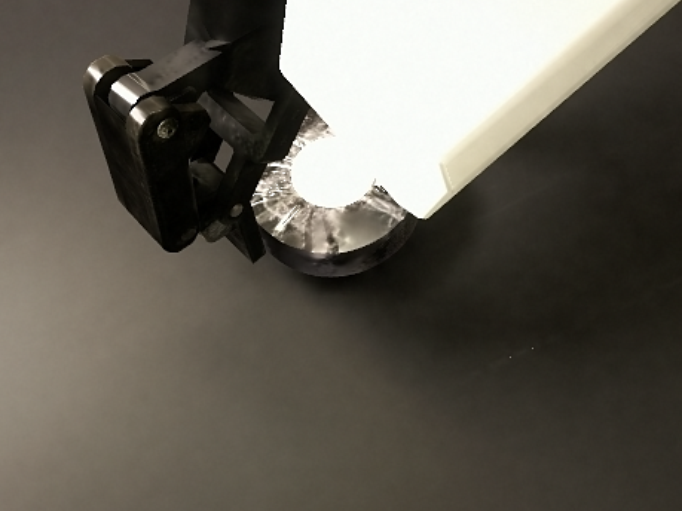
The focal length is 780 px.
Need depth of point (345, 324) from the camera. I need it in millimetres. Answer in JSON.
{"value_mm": 296}
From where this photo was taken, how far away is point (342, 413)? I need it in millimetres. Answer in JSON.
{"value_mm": 279}
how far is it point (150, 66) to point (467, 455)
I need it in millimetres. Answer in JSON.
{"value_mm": 164}
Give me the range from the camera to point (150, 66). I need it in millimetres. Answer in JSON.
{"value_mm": 204}
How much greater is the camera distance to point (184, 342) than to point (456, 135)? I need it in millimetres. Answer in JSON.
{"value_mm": 186}
